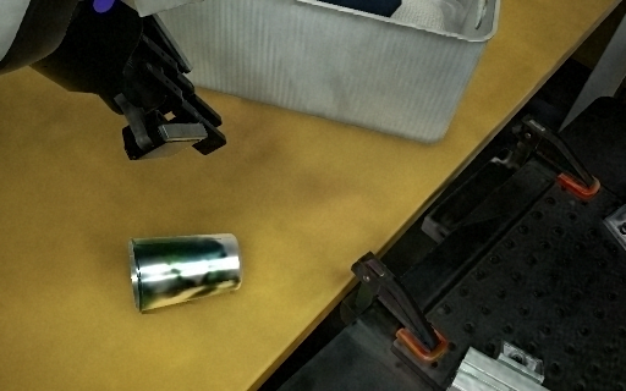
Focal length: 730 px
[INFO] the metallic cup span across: 5.6 centimeters.
